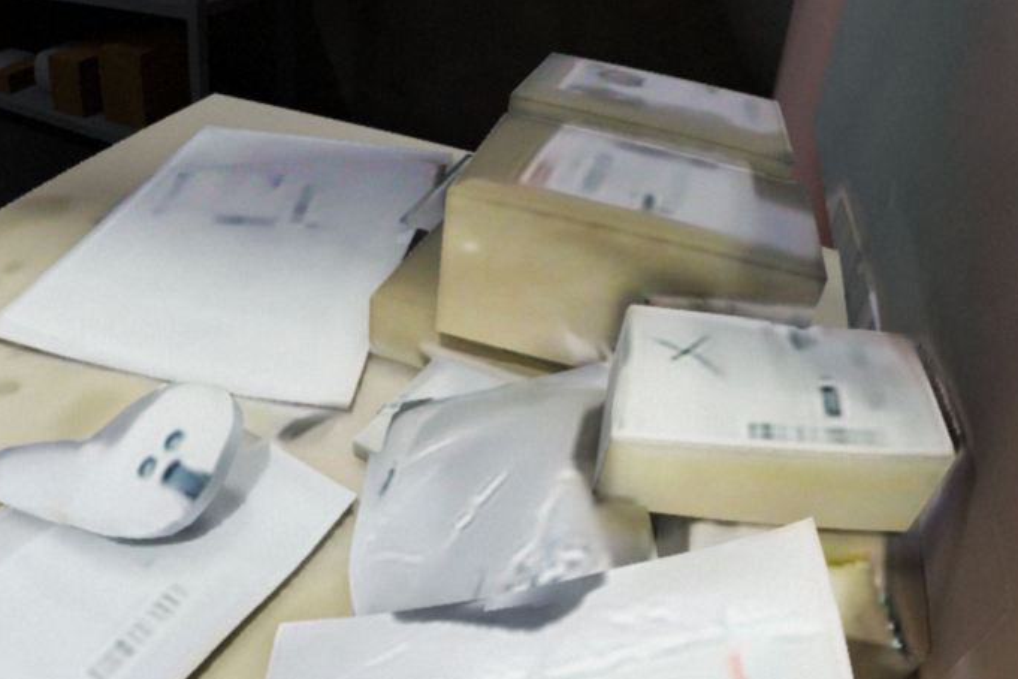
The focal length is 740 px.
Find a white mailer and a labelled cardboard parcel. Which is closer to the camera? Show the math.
White mailer: at (15, 624), depth ≈ 20.5 cm
Labelled cardboard parcel: at (594, 108), depth ≈ 37.3 cm
Comparison: 20.5 < 37.3
Answer: white mailer
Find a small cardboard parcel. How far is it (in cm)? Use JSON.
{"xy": [813, 418], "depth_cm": 23.8}
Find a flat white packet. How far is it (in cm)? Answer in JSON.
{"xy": [432, 383], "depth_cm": 35.2}
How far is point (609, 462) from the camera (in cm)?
23.8
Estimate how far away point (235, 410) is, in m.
0.27
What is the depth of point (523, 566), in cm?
23.1
